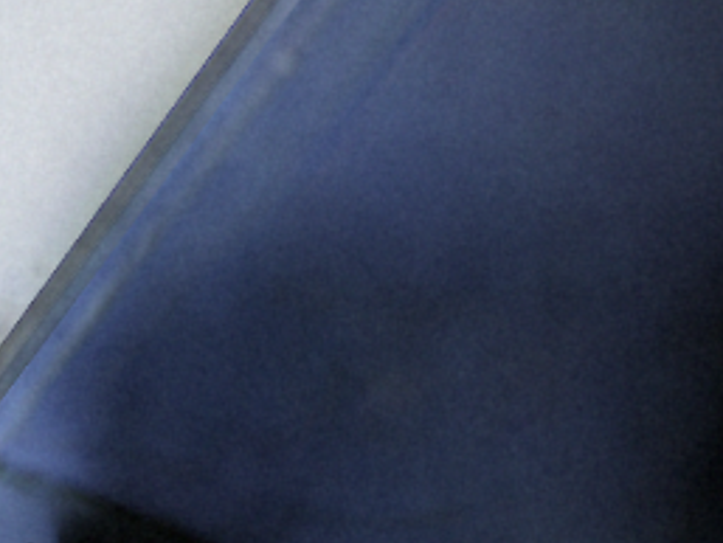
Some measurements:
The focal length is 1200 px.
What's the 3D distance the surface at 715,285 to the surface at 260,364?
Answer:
2.4 inches.
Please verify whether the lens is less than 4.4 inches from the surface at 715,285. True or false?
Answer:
False.
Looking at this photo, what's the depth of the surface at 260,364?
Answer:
6.2 inches.
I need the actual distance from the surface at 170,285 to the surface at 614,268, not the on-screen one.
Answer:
2.2 inches.
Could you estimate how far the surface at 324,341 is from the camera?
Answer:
6.2 inches.
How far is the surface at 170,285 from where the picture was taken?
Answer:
6.0 inches.
